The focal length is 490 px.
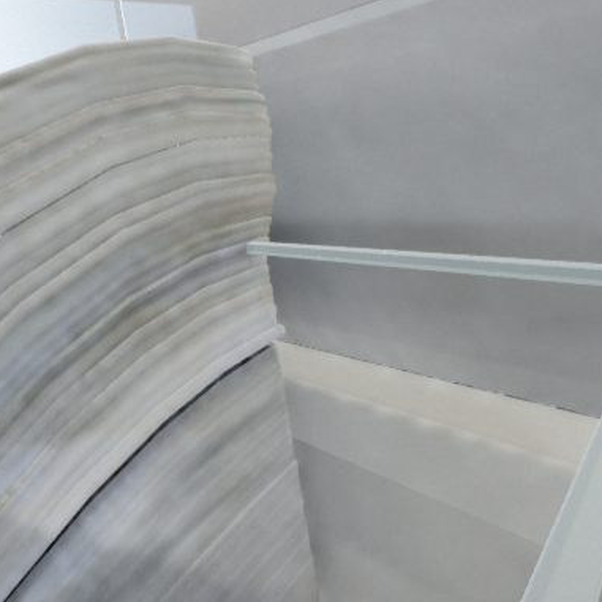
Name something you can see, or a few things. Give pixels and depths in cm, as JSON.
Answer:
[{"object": "folded paper towels", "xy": [79, 131], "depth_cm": 6.1}]

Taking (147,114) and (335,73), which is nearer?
(147,114)

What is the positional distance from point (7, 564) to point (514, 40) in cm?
13.6

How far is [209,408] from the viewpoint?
0.11 meters

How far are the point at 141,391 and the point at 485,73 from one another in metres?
0.10

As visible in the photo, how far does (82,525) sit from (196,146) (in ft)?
0.23

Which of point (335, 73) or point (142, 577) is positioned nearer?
point (142, 577)

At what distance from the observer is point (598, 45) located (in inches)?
4.03

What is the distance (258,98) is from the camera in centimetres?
8.9

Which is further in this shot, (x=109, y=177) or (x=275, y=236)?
(x=275, y=236)

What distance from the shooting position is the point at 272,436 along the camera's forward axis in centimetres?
12.9

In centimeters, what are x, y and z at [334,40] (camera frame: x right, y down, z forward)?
(0.8, -7.2, 12.8)

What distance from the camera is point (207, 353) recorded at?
4.01 inches

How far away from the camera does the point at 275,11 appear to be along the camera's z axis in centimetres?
13.4

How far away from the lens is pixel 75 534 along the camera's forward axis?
0.09 meters

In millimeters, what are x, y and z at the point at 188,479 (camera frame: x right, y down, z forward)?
(-25, 37, 107)

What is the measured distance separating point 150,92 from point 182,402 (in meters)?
0.06

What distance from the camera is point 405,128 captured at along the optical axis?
0.421ft
